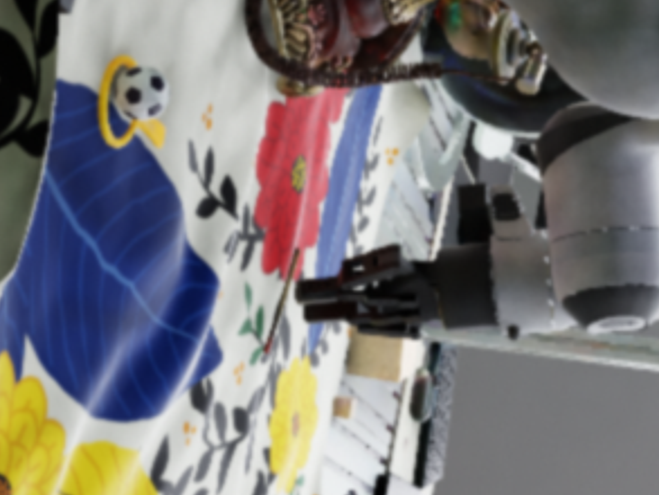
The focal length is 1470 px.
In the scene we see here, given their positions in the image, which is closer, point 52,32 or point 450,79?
point 52,32

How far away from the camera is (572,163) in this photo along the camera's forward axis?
45.66 inches

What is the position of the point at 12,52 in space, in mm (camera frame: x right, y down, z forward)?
(-162, -99, 746)

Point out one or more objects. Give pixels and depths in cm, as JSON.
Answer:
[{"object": "yellow toy magnifying glass", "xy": [156, 138], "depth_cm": 102.1}]

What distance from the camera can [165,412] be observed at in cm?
109.3

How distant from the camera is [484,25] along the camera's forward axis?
1.114 meters

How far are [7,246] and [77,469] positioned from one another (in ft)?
0.978

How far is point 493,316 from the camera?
125.8 cm

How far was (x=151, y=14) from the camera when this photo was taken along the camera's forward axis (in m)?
0.999

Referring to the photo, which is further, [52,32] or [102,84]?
[102,84]

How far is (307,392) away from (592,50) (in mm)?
831

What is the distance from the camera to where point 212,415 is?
120.4 cm

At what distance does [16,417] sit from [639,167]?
53.1 cm

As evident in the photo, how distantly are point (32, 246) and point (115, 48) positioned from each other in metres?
0.151

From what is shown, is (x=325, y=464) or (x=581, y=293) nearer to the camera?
(x=581, y=293)

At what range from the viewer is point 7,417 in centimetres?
88.6

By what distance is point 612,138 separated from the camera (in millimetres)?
1147

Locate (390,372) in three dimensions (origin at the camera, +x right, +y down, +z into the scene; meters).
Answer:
(0.063, 0.130, 1.539)
